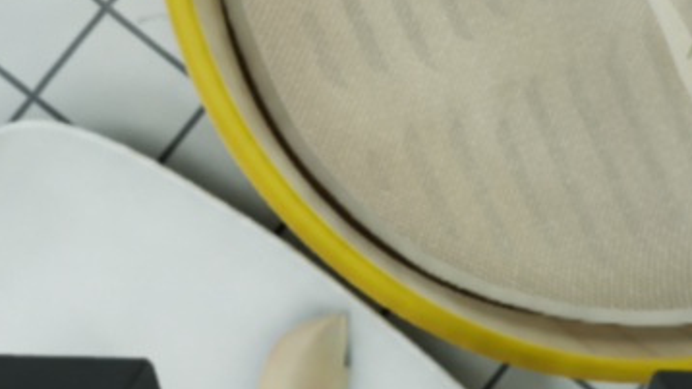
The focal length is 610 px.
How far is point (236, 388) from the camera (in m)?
0.212
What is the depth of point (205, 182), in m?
0.215
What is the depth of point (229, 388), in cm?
21.2
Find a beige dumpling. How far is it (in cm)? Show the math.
Location: (304, 368)
Opposite edges: (259, 378), (349, 378)
Apparent size = 349 - 259 = 90 px
True size ~ 3.1 cm
Depth = focal length * true size / apparent size = 610 * 3.1 / 90 = 21.0 cm
